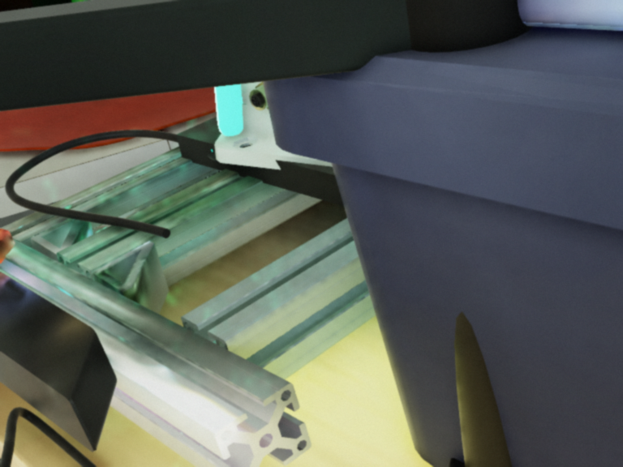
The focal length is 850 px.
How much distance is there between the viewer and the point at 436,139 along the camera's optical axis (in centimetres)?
22.6

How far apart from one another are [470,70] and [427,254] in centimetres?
7.5

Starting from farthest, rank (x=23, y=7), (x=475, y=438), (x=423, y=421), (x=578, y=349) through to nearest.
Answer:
1. (x=23, y=7)
2. (x=423, y=421)
3. (x=475, y=438)
4. (x=578, y=349)

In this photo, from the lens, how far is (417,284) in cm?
28.4

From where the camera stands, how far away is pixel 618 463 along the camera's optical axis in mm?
255

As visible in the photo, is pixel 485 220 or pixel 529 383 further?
pixel 529 383

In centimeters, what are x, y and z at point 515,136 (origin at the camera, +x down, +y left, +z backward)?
(-2.4, -5.0, -20.6)

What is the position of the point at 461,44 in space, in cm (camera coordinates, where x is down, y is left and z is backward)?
(-5.0, -4.0, -22.6)

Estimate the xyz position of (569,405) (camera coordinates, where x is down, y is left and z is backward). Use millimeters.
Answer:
(52, -79, -258)

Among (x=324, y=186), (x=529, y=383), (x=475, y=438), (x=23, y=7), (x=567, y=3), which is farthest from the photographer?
(x=23, y=7)

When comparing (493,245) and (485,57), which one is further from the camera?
(493,245)

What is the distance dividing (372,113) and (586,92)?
0.067 metres

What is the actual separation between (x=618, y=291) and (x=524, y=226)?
1.19 inches

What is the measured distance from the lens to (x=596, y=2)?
20.8cm

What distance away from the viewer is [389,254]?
286 millimetres

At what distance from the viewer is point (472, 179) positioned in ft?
0.731

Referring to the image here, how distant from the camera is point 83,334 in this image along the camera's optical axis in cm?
35.4

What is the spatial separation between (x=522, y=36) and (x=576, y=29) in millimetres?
14

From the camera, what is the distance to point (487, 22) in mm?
223

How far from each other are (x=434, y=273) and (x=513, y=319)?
0.100ft

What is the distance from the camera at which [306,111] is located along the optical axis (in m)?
0.262

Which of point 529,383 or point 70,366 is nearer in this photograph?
point 529,383
